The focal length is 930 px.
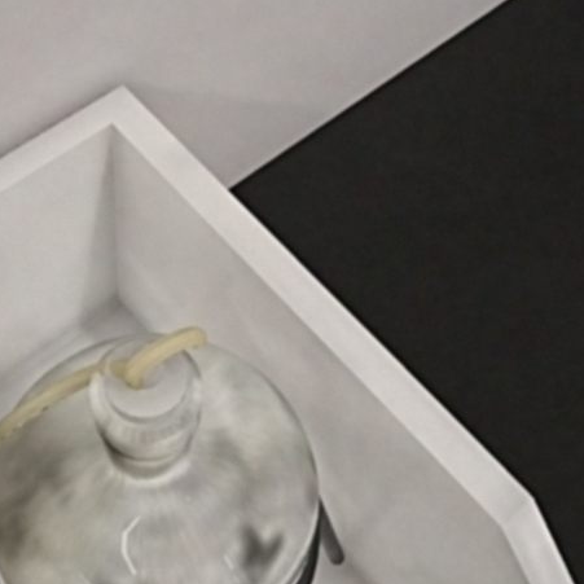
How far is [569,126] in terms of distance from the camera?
44.1cm

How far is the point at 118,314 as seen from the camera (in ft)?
1.205

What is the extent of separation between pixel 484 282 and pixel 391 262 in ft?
0.129

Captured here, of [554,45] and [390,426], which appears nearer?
[390,426]

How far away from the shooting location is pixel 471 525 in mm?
248

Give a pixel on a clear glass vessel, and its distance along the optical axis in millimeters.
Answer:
[83,527], 174 millimeters

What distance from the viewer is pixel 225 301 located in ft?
0.945

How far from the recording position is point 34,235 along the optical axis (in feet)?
0.955

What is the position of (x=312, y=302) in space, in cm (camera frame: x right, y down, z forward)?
(0.5, 0.3, 25.7)

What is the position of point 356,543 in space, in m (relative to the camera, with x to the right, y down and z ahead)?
(0.021, 0.085, 0.321)

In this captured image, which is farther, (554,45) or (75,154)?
(554,45)

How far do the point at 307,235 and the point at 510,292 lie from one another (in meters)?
0.087

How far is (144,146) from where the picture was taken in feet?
0.898

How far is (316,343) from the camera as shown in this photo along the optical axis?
0.841 ft

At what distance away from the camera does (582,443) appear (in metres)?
0.371

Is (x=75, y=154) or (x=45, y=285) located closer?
(x=75, y=154)

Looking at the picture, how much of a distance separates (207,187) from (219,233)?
1.6 centimetres

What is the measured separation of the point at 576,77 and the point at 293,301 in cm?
26.2
